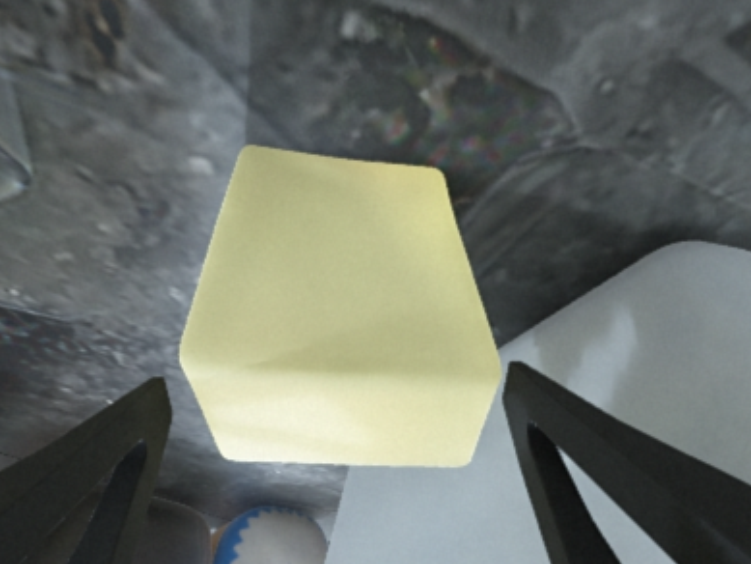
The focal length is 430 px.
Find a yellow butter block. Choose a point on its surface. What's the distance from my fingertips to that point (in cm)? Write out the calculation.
Where the fingertips would meet: at (337, 388), depth: about 11.3 cm
Yellow butter block: at (280, 321), depth: about 9.7 cm
Forward = object depth - fingertip depth = 9.7 - 11.3 = -1.6 cm
Right of the fingertips: about -1.3 cm
Down from the fingertips: about -2.0 cm
Total distance = sqrt(forward^2 + right^2 + down^2) = sqrt((-1.6)^2 + (-1.3)^2 + (-2.0)^2) = 2.9 cm
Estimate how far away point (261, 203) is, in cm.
12.5
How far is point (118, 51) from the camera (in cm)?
12.8
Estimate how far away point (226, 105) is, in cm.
14.0
